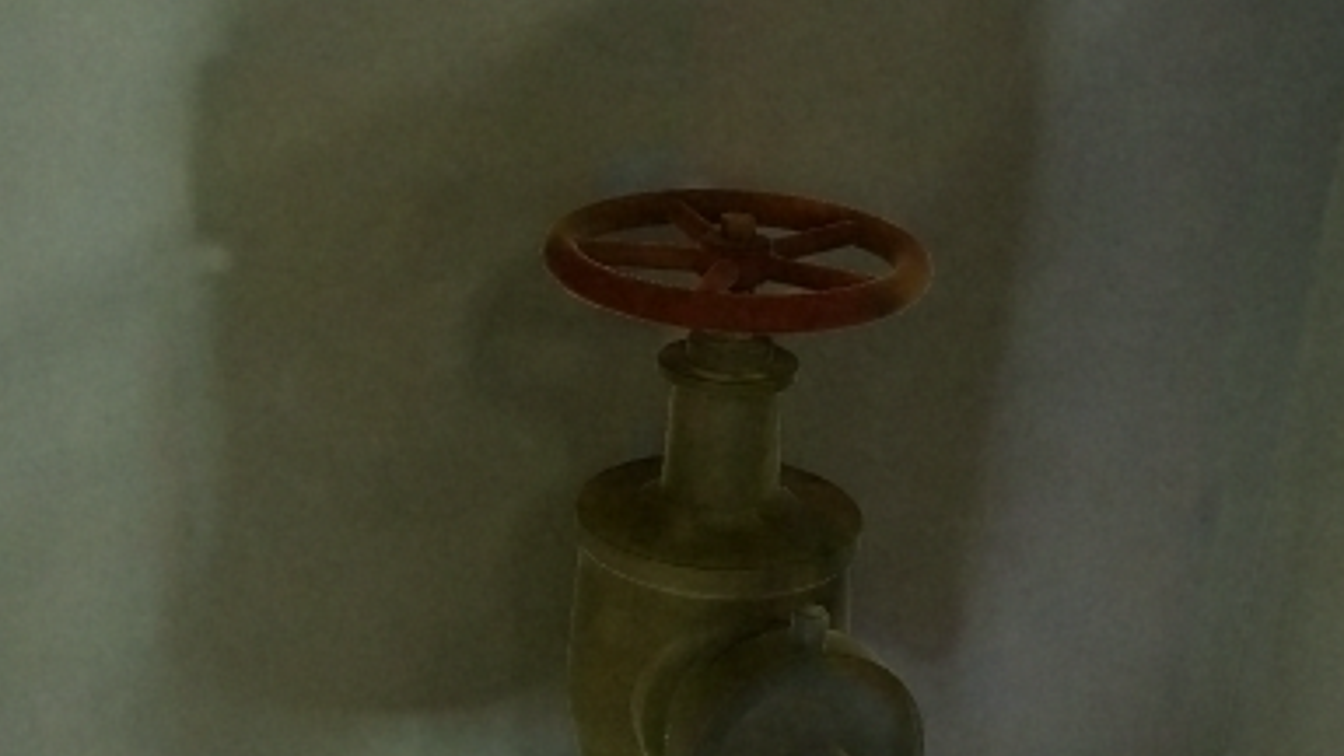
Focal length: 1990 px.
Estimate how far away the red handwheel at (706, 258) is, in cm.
65.5
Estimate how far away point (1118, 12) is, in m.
0.808
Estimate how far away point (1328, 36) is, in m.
0.843
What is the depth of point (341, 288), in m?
0.755
